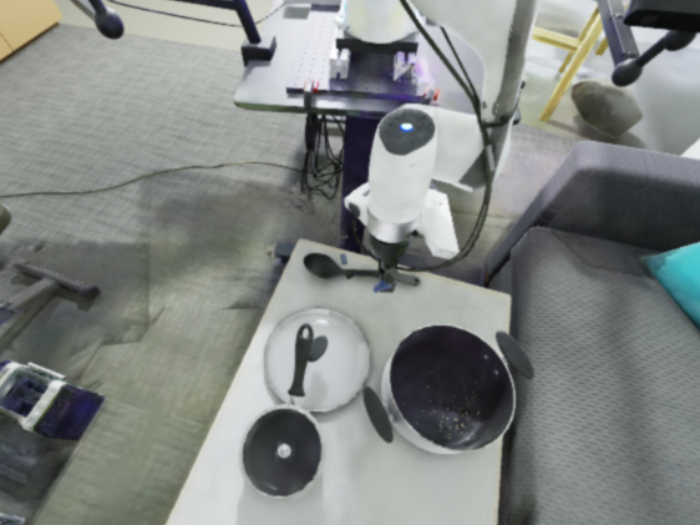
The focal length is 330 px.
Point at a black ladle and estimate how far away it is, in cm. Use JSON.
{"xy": [319, 261], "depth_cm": 82.9}
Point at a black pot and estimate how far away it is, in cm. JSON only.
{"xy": [442, 400], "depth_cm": 67.6}
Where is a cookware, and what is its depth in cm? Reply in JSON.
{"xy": [277, 443], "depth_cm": 58.9}
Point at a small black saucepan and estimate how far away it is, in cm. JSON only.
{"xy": [302, 346], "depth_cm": 62.8}
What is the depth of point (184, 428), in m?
1.060
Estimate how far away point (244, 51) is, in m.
0.751
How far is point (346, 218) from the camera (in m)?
1.058
